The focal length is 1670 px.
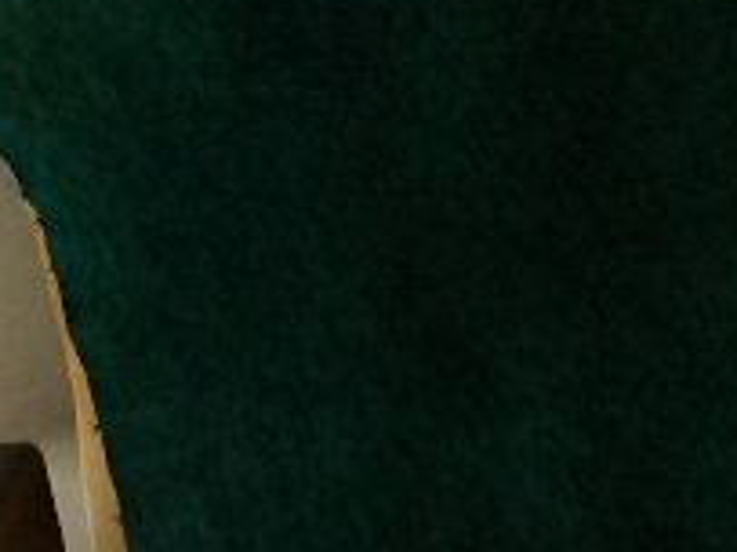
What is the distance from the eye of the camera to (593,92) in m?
0.08

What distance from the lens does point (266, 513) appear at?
0.08 meters

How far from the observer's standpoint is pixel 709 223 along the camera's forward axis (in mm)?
76

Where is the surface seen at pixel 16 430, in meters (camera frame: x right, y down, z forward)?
(-0.025, 0.011, 0.125)

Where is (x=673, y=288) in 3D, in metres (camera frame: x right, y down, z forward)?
(0.014, 0.001, 0.076)

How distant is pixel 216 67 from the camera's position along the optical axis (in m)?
0.08

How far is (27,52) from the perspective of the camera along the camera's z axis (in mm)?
81

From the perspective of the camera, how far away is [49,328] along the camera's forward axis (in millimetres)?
125

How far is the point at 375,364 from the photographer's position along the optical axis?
78 mm

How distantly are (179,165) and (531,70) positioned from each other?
1.7cm

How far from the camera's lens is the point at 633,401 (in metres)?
0.08

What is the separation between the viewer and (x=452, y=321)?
0.08m

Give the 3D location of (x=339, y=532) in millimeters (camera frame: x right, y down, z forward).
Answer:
(-1, 12, 78)
